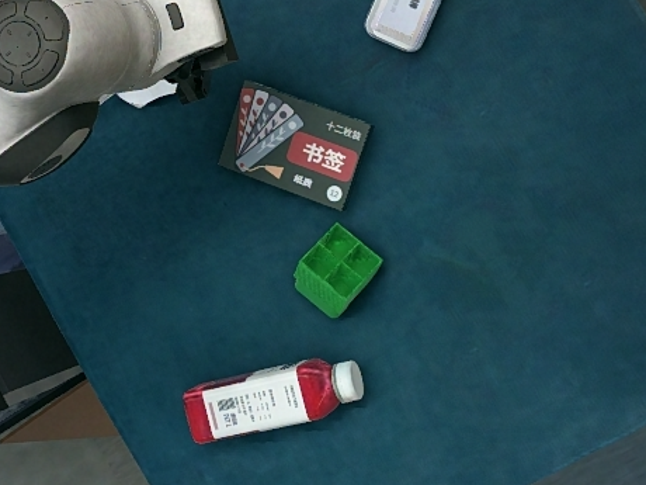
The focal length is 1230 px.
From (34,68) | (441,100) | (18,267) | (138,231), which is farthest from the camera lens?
(18,267)

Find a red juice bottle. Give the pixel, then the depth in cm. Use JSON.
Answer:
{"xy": [285, 394], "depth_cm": 125.9}

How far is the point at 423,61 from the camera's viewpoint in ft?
4.108

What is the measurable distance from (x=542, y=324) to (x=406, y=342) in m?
0.143

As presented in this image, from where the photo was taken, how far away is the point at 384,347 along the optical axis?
1288 mm

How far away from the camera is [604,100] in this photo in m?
1.208

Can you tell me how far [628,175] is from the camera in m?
1.207

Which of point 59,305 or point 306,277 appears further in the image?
point 59,305

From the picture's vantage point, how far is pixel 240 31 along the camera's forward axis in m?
1.301

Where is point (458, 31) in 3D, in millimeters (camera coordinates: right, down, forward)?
(136, -212, 1240)

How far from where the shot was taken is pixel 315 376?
1254 mm

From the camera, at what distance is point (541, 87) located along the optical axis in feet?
4.012

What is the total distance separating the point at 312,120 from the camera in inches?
49.93

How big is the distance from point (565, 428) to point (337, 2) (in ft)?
1.619

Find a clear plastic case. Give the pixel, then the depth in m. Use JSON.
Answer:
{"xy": [403, 7], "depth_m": 1.219}

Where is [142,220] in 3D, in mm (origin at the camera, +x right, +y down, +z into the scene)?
(-197, -24, 1348)

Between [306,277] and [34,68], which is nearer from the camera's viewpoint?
[34,68]

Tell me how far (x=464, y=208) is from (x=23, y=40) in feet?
1.731

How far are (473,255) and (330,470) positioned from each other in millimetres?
279
